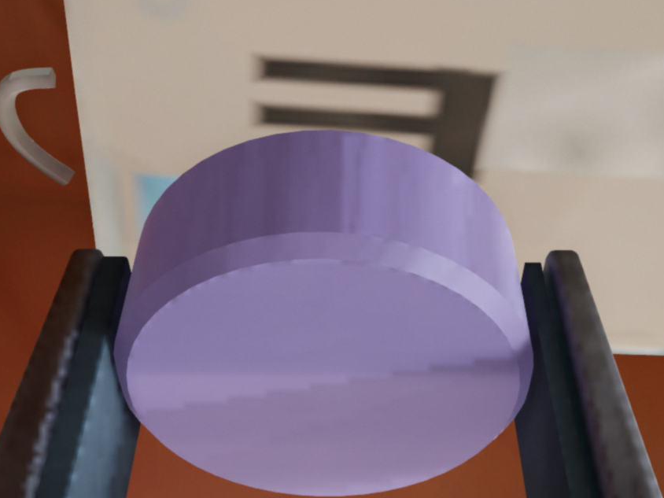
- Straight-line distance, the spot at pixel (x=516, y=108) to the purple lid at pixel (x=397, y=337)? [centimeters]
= 3.7
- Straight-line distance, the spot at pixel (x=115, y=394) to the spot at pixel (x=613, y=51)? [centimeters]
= 7.4
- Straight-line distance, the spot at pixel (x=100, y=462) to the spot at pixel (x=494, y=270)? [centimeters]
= 4.9
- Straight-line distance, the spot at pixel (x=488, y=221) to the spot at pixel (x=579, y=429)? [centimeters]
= 2.6
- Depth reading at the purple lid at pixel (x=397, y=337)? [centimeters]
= 10.0
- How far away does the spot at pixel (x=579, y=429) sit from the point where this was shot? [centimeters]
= 9.6
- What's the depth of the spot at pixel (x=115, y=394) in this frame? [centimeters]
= 10.7
